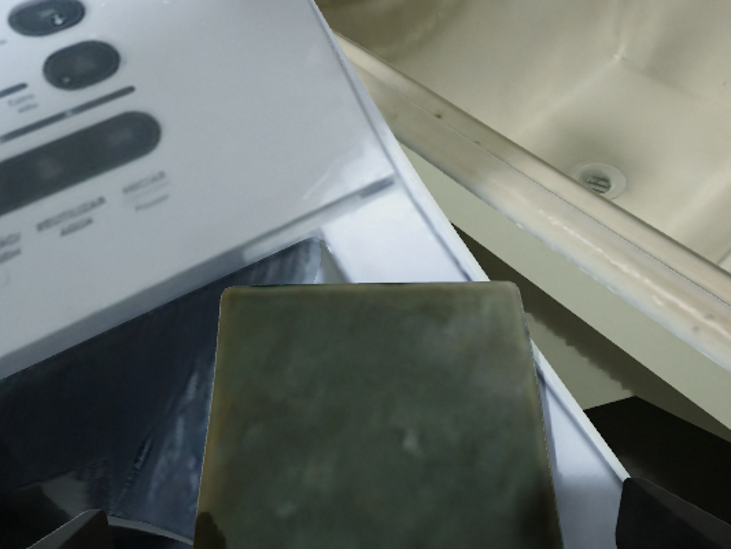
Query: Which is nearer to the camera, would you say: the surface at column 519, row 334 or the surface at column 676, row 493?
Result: the surface at column 519, row 334
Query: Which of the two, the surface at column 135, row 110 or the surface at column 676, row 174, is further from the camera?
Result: the surface at column 676, row 174
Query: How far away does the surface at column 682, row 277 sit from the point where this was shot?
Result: 263 mm
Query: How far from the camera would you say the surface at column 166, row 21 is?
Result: 218 mm
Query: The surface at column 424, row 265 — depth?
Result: 188 mm
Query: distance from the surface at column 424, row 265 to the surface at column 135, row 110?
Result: 112 mm
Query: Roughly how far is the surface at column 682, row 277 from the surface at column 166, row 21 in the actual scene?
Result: 235 mm
